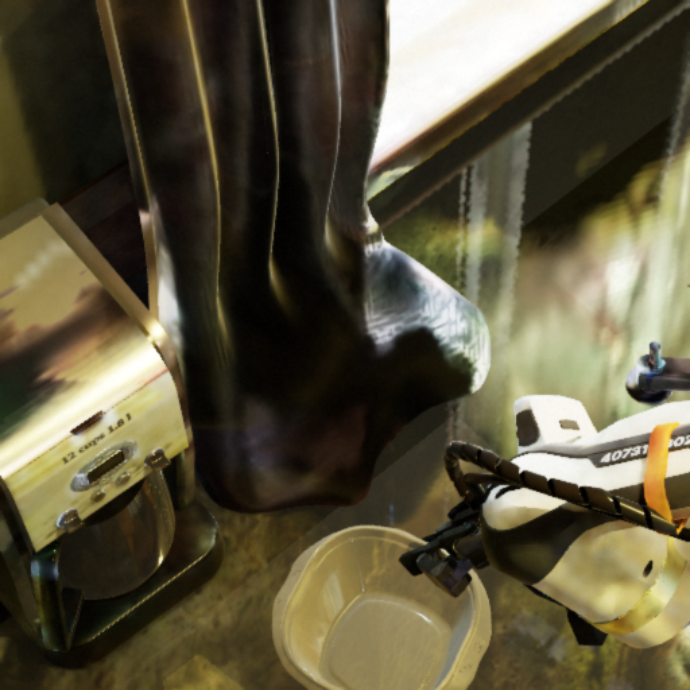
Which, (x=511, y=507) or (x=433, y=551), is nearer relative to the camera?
(x=511, y=507)

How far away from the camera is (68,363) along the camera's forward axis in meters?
1.229

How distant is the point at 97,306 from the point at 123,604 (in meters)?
0.332

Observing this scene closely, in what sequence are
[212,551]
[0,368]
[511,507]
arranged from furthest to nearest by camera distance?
[212,551] → [0,368] → [511,507]

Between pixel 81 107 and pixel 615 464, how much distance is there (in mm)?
557

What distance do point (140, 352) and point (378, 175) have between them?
567 millimetres

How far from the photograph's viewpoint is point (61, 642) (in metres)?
1.377

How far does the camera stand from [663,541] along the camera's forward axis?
1.136 metres

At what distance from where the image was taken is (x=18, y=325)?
1.243 m

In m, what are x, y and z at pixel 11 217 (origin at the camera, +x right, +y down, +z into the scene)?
(-0.272, -0.104, 1.311)

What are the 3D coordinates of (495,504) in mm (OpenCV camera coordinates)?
(105, 111, 1122)

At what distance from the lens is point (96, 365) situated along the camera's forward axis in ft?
4.038

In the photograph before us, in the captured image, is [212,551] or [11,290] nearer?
[11,290]

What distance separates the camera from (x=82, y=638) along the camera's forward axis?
143.7cm

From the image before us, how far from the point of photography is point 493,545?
3.671 feet

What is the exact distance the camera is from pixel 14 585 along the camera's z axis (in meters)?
1.366

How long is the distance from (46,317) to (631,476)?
0.473 metres

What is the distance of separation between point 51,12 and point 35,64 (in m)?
0.047

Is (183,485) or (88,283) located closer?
(88,283)

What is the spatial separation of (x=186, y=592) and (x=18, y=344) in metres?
0.361

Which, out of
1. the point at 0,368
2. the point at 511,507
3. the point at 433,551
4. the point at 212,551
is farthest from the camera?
the point at 212,551

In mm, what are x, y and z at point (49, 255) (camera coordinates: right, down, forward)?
(-235, -71, 1276)

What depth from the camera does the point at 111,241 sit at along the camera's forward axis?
1482 millimetres
